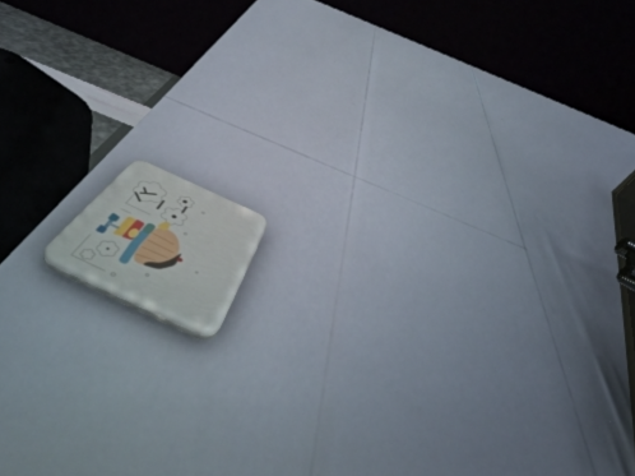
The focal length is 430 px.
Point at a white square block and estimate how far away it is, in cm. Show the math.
Position in the image: (133, 244)
Endpoints: (84, 208), (240, 282)
Apparent size = √((240 − 84)² + (282 − 208)²) = 173 px
Real size ≈ 5.6 cm
Depth = focal length × real size / apparent size = 430 × 5.6 / 173 = 13.9 cm
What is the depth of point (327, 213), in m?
0.185
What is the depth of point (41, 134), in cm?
45.5
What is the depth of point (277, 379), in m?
0.126
